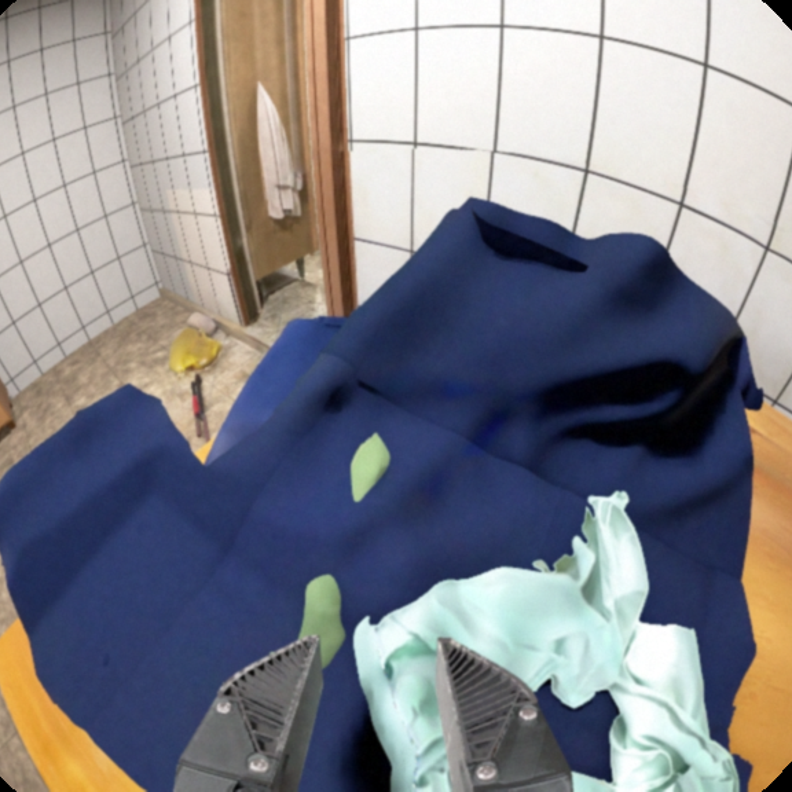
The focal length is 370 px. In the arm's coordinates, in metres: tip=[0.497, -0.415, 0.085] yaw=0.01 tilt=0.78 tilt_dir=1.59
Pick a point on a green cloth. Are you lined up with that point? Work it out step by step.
Green cloth: pixel (332, 640)
Spot straight below the gripper: (380, 663)
Offset right in the picture ≈ -0.026 m
Offset up in the picture ≈ 0.015 m
Picture right, in the arm's axes = (cos(yaw), sin(yaw)) = (cos(0.01), sin(0.01)) = (1.000, 0.010)
Picture up, in the arm's axes = (-sin(yaw), cos(yaw)) = (-0.010, 1.000)
Move = offset right × picture right + offset up × picture up = -0.026 × (1.000, 0.010) + 0.015 × (-0.010, 1.000) = (-0.026, 0.015) m
New position = tip + move = (0.497, -0.415) + (-0.026, 0.015) = (0.471, -0.400) m
Distance to move = √((-0.026)² + 0.015²) = 0.030 m
Lined up (within 0.02 m)? 0.030 ≥ 0.02, so no
